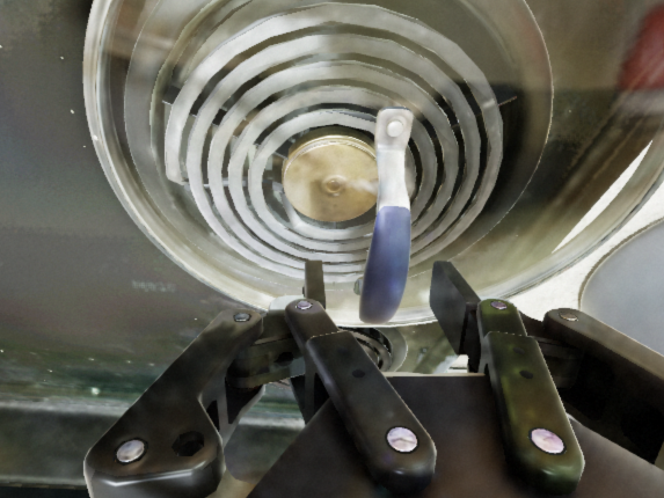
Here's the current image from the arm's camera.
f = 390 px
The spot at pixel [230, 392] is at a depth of 11.7 cm.
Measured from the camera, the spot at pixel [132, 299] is 33.7 cm away.
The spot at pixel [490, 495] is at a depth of 6.7 cm.
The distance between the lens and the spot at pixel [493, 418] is 8.3 cm.
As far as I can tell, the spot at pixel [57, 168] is 23.4 cm from the camera.
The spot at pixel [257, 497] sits 6.5 cm from the camera.
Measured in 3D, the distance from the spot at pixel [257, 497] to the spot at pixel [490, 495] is 3.9 cm.
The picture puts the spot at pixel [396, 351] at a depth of 40.4 cm.
